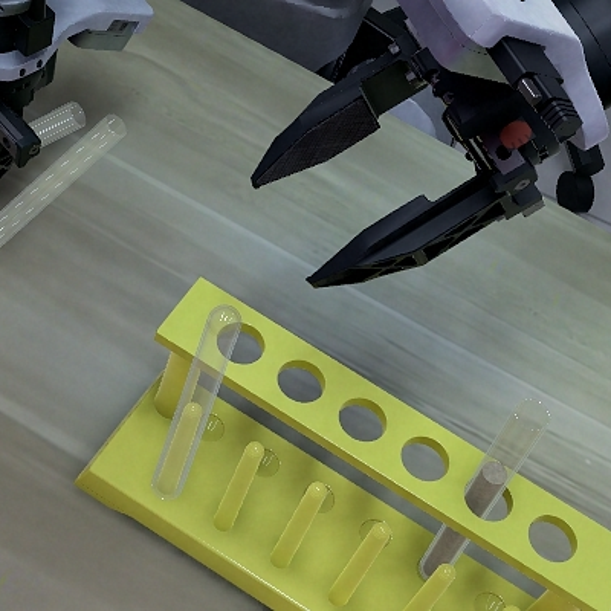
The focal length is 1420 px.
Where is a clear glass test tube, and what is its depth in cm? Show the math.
Position in the image: (506, 449)
Edge pixels: (490, 446), (520, 467)
Size in the image = sqrt((520 - 490)^2 + (467 - 446)^2) = 37 px
Real size ≈ 1.5 cm
Depth = focal length * real size / size in the image = 1420 * 1.5 / 37 = 57.6 cm
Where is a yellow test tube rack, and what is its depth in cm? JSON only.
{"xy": [257, 514], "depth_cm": 67.2}
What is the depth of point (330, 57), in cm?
95.0
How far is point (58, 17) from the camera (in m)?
0.667
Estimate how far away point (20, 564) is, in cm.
65.1
